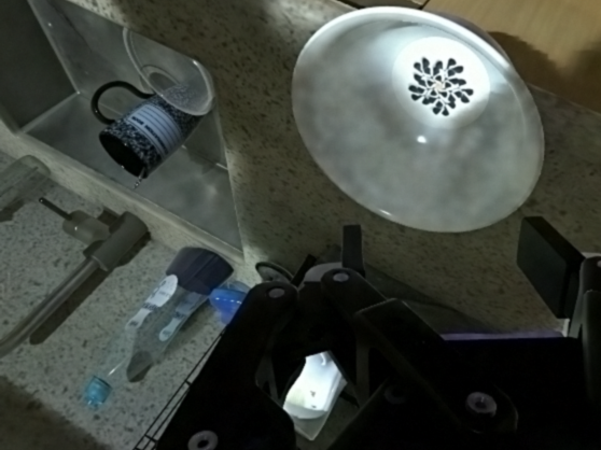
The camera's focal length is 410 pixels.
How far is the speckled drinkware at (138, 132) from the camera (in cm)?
63.8
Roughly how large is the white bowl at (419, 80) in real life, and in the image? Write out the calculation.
Actual size ≈ 14.4 cm
Edges: (291, 104), (543, 134)
Size in pixels = sqrt((543 - 291)^2 + (134 - 104)^2) = 254 px
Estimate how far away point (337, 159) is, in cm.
29.0
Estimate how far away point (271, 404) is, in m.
0.080
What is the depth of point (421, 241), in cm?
41.1
